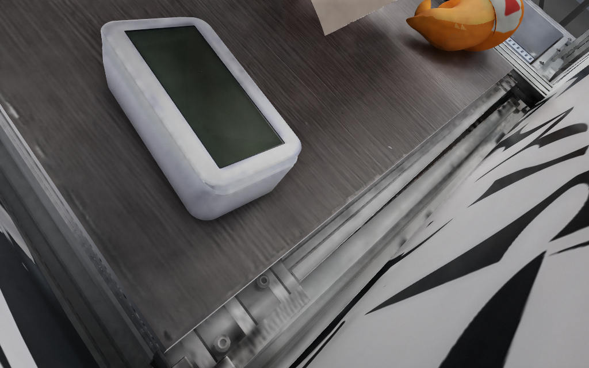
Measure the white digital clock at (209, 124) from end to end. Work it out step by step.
Physical span ≈ 13.6 cm
Endpoints: (142, 19), (257, 197)
Span in the image = √((257 - 142)² + (197 - 19)²) = 212 px
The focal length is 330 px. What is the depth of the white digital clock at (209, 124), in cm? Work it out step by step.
Distance from the camera = focal length · physical span / span in the image = 330 · 13.6 / 212 = 21.2 cm
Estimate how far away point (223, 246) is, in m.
0.20
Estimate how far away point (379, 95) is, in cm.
36.9
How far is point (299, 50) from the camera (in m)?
0.35
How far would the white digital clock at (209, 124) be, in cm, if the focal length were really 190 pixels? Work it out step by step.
Distance from the camera = focal length · physical span / span in the image = 190 · 13.6 / 212 = 12.2 cm
